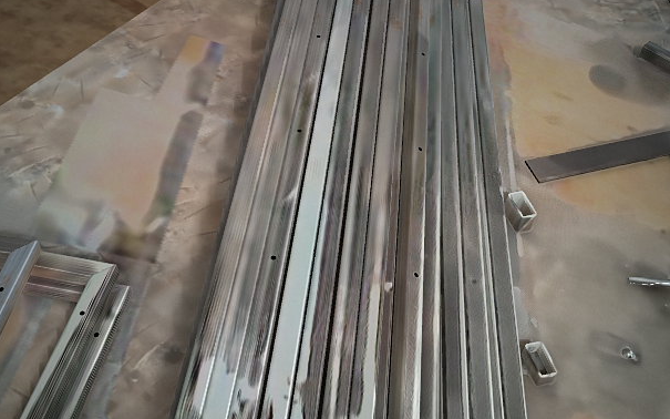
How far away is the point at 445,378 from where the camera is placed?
0.51m

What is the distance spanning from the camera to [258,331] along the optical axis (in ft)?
1.55

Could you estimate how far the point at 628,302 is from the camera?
0.60 m

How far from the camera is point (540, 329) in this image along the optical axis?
57.6cm

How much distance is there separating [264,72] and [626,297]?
36.3 cm

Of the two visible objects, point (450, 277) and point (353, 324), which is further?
point (450, 277)

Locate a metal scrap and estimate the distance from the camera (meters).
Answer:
(527,348), 0.550 meters

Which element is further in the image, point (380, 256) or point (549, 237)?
point (549, 237)

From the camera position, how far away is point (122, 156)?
2.211ft

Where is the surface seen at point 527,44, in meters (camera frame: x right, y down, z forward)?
(0.212, -0.181, 0.817)

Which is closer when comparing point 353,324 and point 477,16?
point 353,324

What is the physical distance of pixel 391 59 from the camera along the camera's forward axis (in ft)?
2.17

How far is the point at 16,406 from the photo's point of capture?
513 millimetres

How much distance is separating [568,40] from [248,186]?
1.502 feet

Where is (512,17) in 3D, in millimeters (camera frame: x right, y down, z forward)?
(203, -220, 851)

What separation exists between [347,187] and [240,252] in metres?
0.11

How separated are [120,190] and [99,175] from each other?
0.088ft

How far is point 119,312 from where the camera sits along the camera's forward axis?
0.55m

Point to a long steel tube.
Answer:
[411,284]
